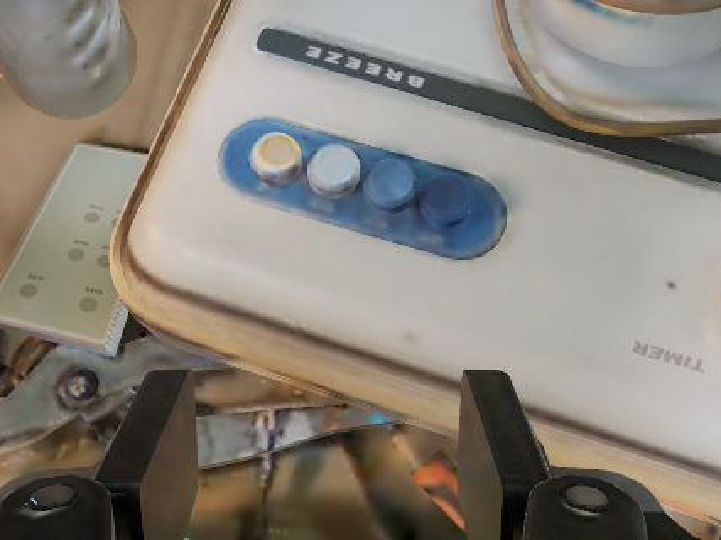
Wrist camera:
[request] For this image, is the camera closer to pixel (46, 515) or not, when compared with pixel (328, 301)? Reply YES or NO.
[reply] YES
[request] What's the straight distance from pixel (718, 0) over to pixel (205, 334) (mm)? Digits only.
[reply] 190
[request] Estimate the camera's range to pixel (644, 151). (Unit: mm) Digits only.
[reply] 276
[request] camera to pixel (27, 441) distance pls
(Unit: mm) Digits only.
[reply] 284
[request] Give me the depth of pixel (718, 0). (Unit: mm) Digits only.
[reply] 259
